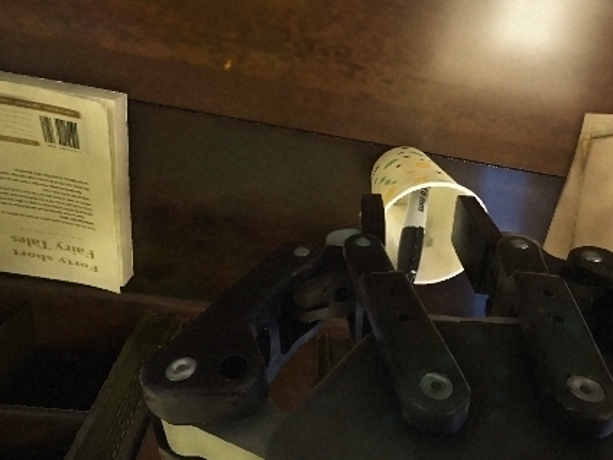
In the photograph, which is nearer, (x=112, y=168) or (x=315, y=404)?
(x=315, y=404)

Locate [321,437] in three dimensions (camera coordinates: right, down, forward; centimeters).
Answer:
(0.3, 3.5, 7.1)

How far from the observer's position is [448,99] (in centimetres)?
36.1

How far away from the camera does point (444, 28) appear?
0.337 meters

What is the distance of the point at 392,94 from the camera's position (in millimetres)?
360

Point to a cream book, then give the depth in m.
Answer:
[42,182], 0.383 m

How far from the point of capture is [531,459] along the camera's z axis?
0.065 m

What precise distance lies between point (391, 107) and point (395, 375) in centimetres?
32.6

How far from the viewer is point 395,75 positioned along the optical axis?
1.158 ft

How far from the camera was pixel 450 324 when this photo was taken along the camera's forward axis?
0.307 ft

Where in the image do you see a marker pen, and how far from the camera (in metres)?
(415, 197), 0.344 metres

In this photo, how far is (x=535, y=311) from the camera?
0.283 ft

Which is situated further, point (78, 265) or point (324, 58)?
point (78, 265)

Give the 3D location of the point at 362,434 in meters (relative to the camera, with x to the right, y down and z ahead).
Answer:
(0.010, 0.034, 0.071)

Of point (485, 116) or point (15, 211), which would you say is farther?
point (15, 211)

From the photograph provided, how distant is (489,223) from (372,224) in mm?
40

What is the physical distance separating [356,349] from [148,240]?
393 millimetres

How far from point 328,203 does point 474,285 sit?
28.1cm

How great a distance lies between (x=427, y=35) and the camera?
1.112 feet
